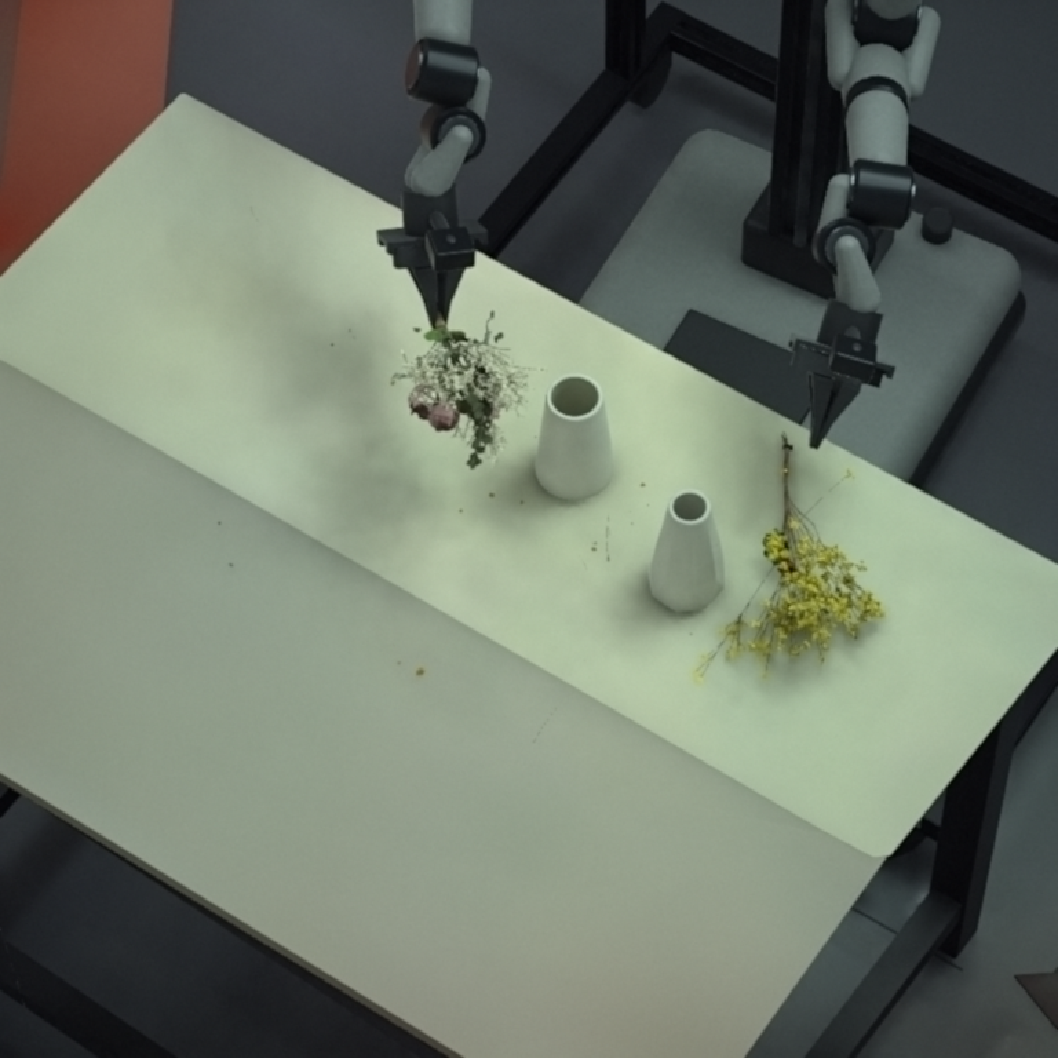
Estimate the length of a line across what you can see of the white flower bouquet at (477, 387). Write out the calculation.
Real size: about 11.9 cm
Edge pixels: (425, 354), (524, 417)
Size in pixels = sqrt((524 - 425)^2 + (417 - 354)^2) = 117 px
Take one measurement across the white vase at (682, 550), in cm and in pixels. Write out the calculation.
Real size: about 6.6 cm
Edge pixels: (654, 550), (721, 550)
Size in pixels = 721 - 654 = 67 px
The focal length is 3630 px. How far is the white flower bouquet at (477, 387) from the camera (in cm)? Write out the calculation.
Depth = focal length * real size / size in pixels = 3630 * 11.9 / 117 = 369.2 cm
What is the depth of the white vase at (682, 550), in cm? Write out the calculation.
Depth = focal length * real size / size in pixels = 3630 * 6.6 / 67 = 357.6 cm
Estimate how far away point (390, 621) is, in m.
3.597
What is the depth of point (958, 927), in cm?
418.5
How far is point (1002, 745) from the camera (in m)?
3.841
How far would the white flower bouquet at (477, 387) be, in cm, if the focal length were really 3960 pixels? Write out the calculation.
Depth = focal length * real size / size in pixels = 3960 * 11.9 / 117 = 402.8 cm
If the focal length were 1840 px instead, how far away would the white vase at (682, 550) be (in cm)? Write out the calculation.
Depth = focal length * real size / size in pixels = 1840 * 6.6 / 67 = 181.3 cm
